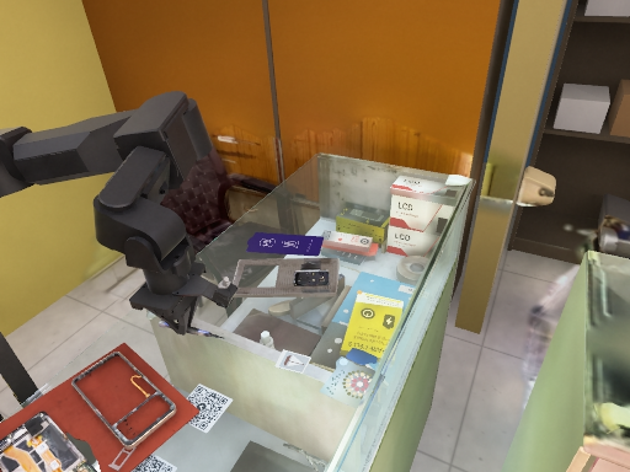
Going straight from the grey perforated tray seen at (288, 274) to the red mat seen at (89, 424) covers 39.9 cm.
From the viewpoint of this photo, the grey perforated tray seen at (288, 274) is 83.3 cm away.
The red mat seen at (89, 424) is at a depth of 59.3 cm.
